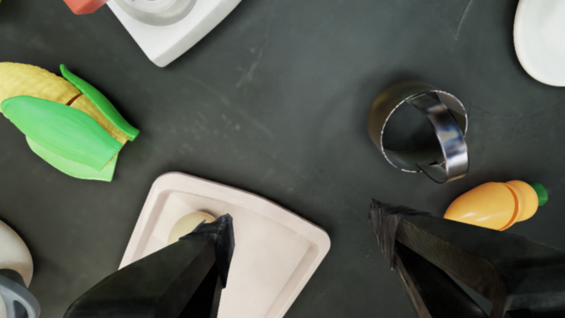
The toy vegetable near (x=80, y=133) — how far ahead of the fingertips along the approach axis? Roughly 6.2 cm.
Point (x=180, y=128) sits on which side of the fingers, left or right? Left, I think.
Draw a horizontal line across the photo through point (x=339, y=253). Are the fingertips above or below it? The fingertips appear above point (x=339, y=253) in the photo.
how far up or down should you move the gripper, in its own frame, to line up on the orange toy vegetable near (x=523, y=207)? The gripper's vertical error to the orange toy vegetable near (x=523, y=207), expressed in its own frame, is 5.2 cm down.
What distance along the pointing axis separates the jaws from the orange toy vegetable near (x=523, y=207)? Estimated 7.3 cm.
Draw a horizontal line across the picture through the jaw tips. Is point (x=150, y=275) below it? Yes.
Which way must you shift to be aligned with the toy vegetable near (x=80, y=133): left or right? Hmm, left.
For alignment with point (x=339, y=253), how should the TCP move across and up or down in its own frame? Needs 4.7 cm to the right and 11.7 cm down to point at point (x=339, y=253).
